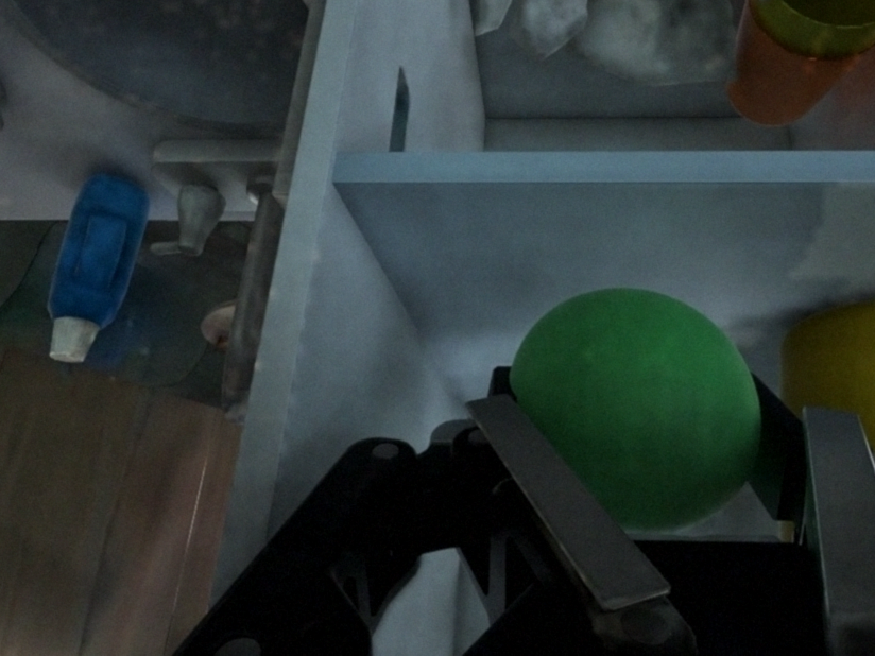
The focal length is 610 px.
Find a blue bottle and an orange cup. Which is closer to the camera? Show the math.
Blue bottle: pixel (109, 244), depth ≈ 39.8 cm
Orange cup: pixel (761, 79), depth ≈ 35.6 cm
Depths: 35.6 < 39.8
Answer: orange cup
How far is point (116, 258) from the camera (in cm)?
40.1
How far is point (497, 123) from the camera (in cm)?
48.5
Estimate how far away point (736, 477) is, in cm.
13.4
